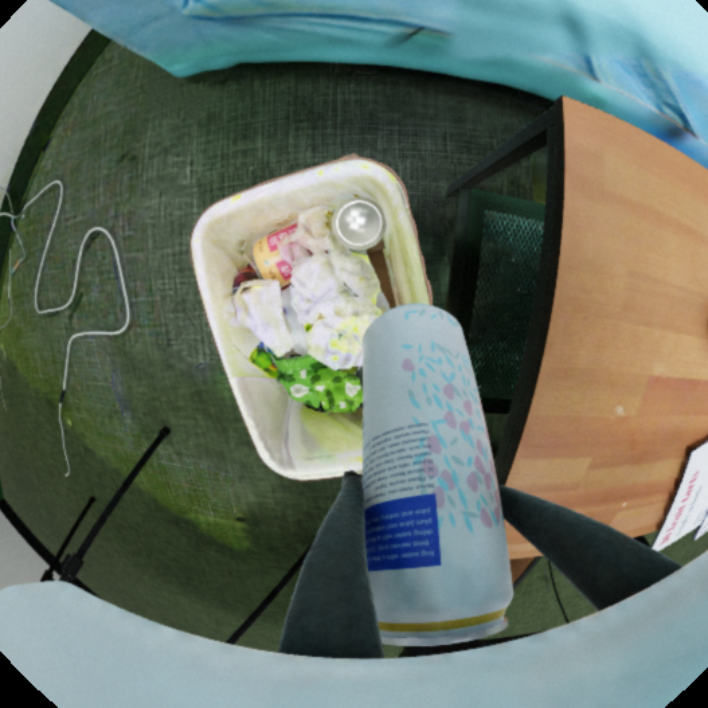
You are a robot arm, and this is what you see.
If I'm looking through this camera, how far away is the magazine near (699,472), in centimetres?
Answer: 24 centimeters or so.
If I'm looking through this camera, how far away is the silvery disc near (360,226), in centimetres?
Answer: 34 centimeters or so.
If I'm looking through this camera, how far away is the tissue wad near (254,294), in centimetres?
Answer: 34 centimeters or so.
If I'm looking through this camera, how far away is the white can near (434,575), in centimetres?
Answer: 8 centimeters or so.
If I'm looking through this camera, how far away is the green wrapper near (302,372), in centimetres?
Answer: 42 centimeters or so.
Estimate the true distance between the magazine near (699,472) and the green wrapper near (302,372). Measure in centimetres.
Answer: Roughly 56 centimeters in a straight line.
